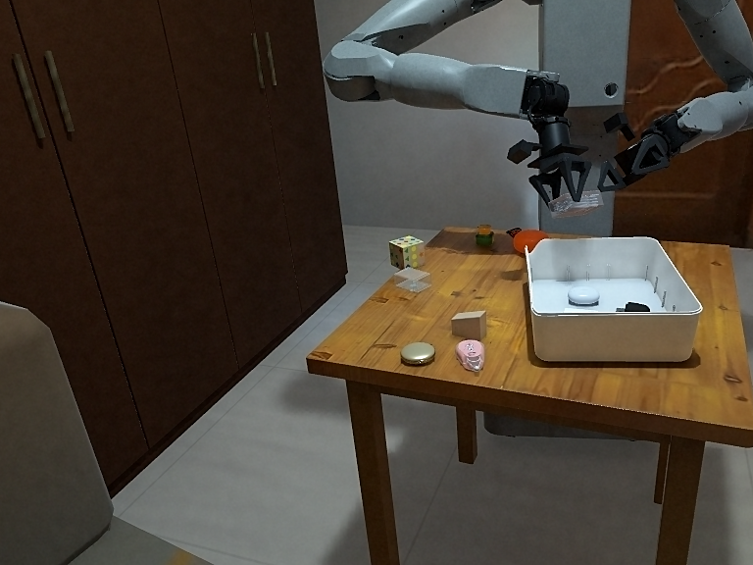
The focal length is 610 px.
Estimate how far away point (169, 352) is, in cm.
183.6
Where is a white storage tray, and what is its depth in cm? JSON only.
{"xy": [627, 336], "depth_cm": 89.9}
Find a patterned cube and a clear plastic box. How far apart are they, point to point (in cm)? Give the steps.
Patterned cube: pixel (404, 255), depth ~ 129.2 cm
Clear plastic box: pixel (418, 281), depth ~ 119.5 cm
Difference in the image plane ~ 6.3 cm
Depth difference = 129.2 - 119.5 = 9.7 cm
Total distance = sqrt(difference in the image plane**2 + depth difference**2) = sqrt(6.3**2 + 9.7**2) = 11.6 cm
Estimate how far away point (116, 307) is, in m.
1.635
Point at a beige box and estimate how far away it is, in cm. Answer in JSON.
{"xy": [462, 325], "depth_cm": 101.6}
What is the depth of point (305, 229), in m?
2.534
